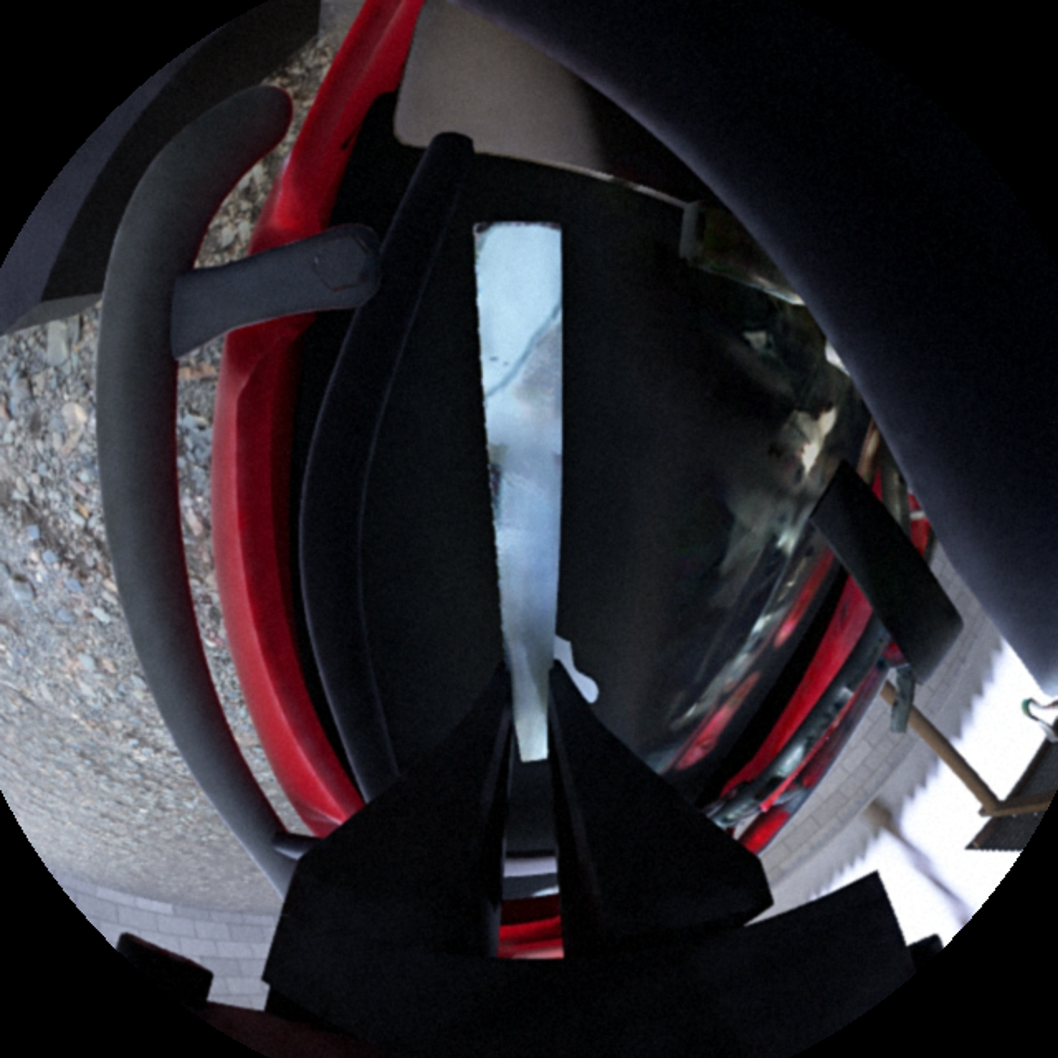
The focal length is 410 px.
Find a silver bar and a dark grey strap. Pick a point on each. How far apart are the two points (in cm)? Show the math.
Silver bar: at (529, 607), depth ≈ 8.4 cm
Dark grey strap: at (931, 615), depth ≈ 7.0 cm
Offset in the image plane ≈ 10.9 cm
Depth offset = 8.4 − 7.0 = 1.4 cm
Total distance = √(offset in the image plane² + depth offset²) = √(10.9² + 1.4²) = 11.0 cm
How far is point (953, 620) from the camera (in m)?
0.069
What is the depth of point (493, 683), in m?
0.085
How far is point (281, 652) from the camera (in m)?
0.071
